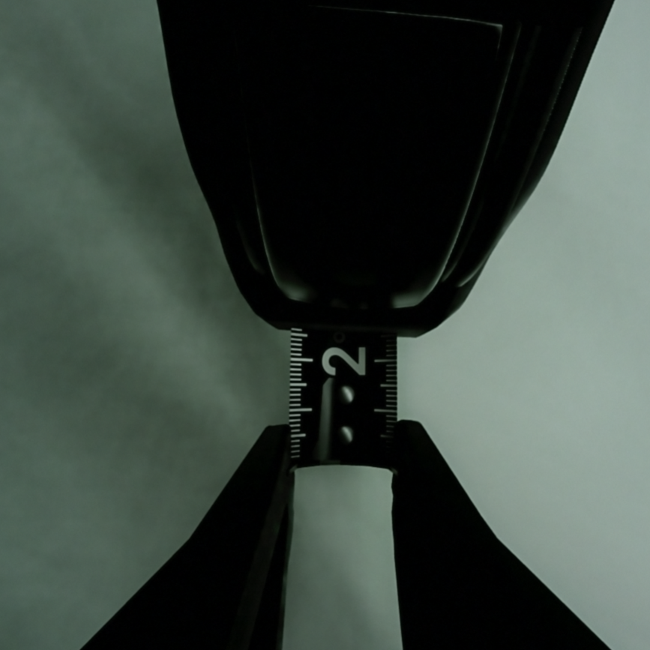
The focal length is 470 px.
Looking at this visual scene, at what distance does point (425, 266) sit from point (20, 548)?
0.508ft

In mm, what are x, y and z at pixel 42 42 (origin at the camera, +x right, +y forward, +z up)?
(-96, 165, 96)

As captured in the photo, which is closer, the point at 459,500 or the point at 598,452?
the point at 459,500

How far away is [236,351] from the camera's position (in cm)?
14.6

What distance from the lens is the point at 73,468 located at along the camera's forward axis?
0.480 ft

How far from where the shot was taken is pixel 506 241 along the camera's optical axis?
0.14 m

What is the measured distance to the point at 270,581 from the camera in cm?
8.0

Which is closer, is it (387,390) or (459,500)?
(459,500)

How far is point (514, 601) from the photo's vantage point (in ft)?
0.16

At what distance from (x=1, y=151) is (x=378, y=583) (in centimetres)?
18.1

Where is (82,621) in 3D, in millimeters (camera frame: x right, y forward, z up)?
(-71, 140, -87)

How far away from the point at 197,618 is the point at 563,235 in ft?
0.45

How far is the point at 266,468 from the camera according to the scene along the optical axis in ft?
0.25

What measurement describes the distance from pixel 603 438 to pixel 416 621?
0.288 feet

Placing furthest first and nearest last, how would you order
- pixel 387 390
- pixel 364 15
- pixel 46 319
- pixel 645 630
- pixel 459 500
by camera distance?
1. pixel 46 319
2. pixel 645 630
3. pixel 387 390
4. pixel 459 500
5. pixel 364 15

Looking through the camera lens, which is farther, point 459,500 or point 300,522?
point 300,522

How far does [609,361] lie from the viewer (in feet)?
0.45

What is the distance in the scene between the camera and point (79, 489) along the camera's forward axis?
145 mm

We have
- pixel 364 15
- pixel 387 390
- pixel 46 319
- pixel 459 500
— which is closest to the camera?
pixel 364 15

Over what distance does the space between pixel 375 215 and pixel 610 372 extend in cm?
12.0

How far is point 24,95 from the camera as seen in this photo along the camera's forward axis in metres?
0.16

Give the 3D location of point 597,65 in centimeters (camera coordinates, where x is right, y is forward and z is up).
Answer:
(8.5, 14.7, 8.1)

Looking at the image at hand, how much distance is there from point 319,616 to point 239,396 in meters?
0.07
